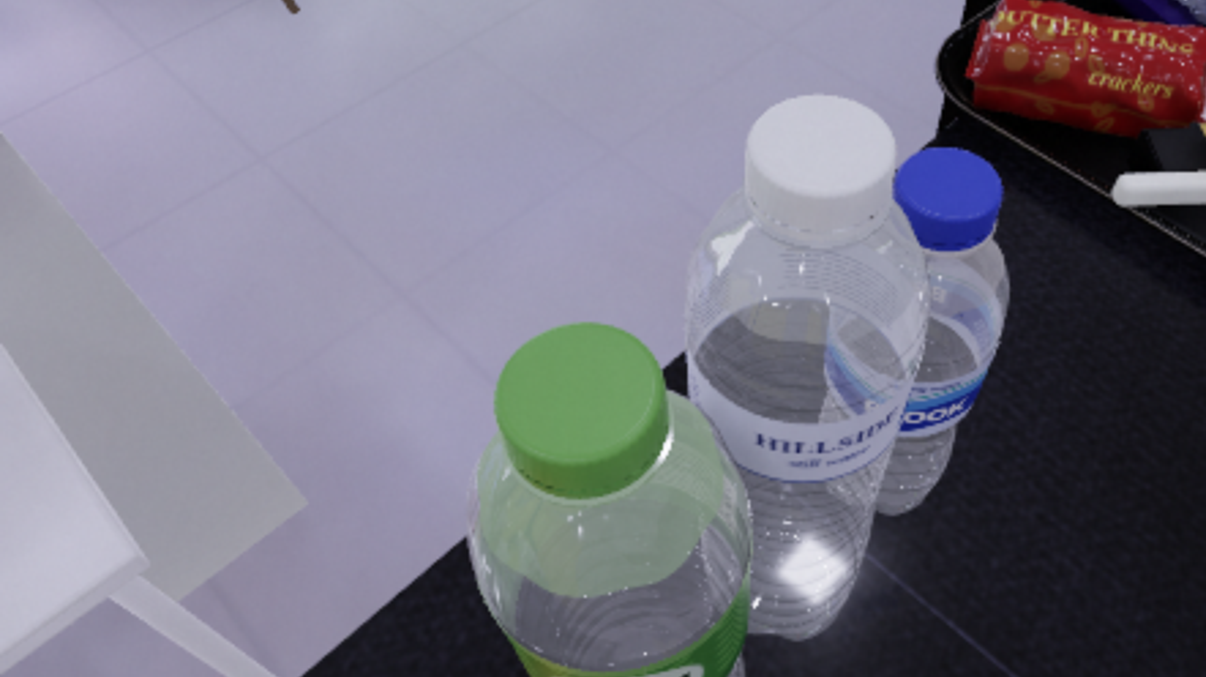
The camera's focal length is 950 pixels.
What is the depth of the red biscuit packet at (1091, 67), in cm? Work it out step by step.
True span ≈ 5.9 cm
Opposite edges: (1081, 128), (1100, 16)
Apparent span = √((1100 - 1081)² + (128 - 16)²) = 114 px
Distance from the camera = focal length · true span / apparent span = 950 · 5.9 / 114 = 49.2 cm
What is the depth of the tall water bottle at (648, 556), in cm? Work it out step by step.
True span ≈ 5.8 cm
Opposite edges: (469, 556), (750, 556)
Apparent span = 750 - 469 = 281 px
Distance from the camera = focal length · true span / apparent span = 950 · 5.8 / 281 = 19.6 cm
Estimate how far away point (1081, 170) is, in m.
0.512
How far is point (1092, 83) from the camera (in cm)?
49.9
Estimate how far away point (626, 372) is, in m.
0.169
